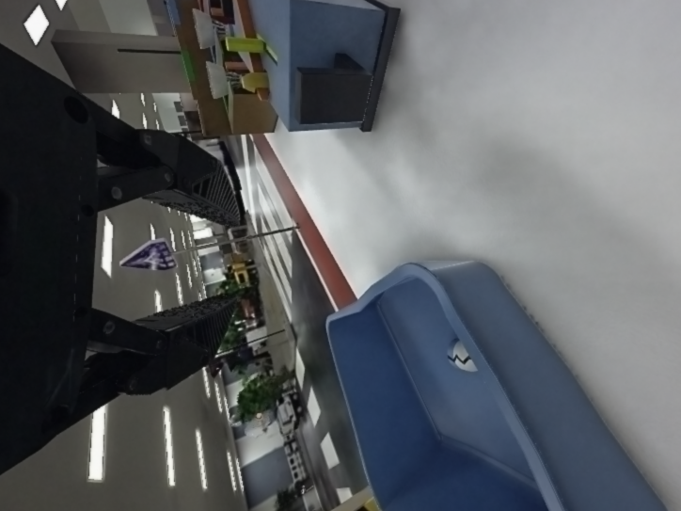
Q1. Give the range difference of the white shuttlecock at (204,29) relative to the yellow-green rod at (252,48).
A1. approx. 269 mm

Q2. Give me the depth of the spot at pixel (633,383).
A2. approx. 160 mm

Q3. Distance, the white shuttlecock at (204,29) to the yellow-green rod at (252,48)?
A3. approx. 406 mm

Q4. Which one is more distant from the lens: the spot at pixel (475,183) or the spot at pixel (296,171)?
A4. the spot at pixel (296,171)

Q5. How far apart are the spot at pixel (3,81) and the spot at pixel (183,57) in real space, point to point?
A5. approx. 628 mm

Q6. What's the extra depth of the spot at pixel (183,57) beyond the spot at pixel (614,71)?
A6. approx. 387 mm

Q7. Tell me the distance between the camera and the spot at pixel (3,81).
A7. approx. 51 mm

